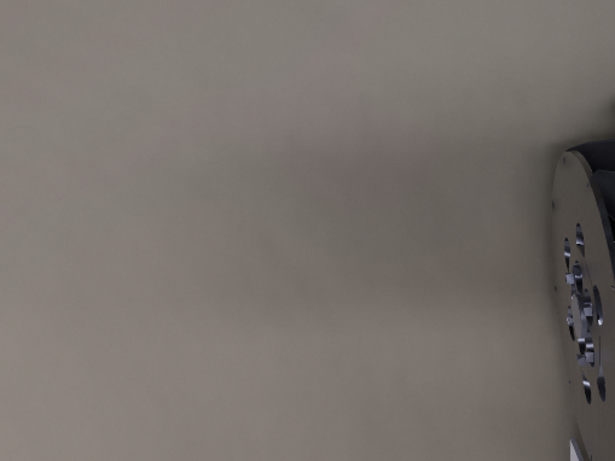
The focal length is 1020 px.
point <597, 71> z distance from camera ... 63.7 centimetres.
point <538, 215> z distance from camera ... 66.9 centimetres.
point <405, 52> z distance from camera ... 63.8 centimetres.
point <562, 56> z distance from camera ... 63.5 centimetres.
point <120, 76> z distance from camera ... 65.1 centimetres.
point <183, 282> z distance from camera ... 69.5 centimetres.
